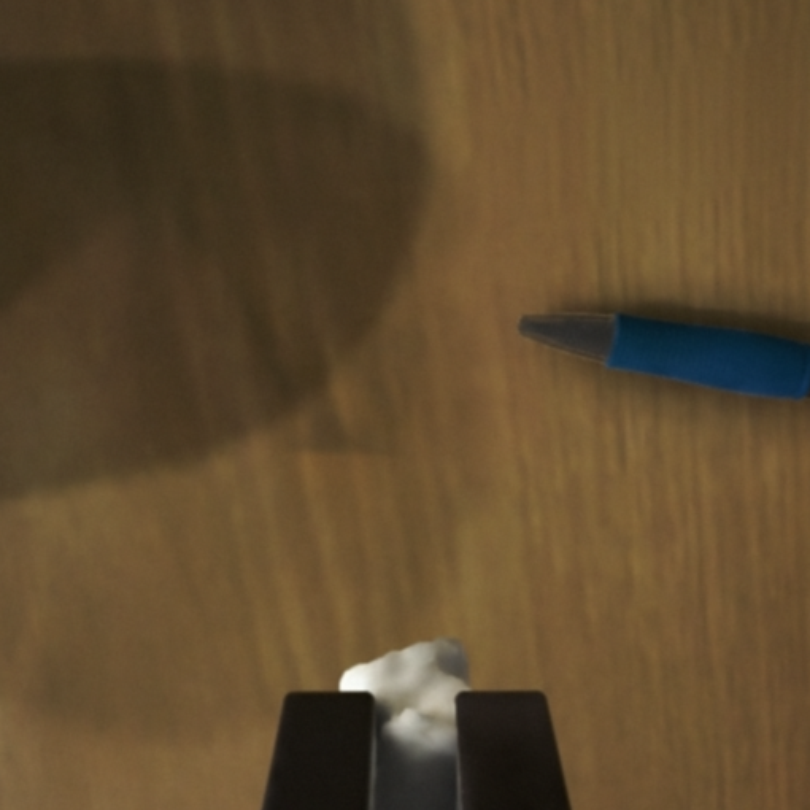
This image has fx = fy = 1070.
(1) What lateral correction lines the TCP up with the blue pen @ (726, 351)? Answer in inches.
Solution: right by 2.2 inches
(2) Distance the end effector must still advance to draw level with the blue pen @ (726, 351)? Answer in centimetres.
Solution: ~11.2 centimetres
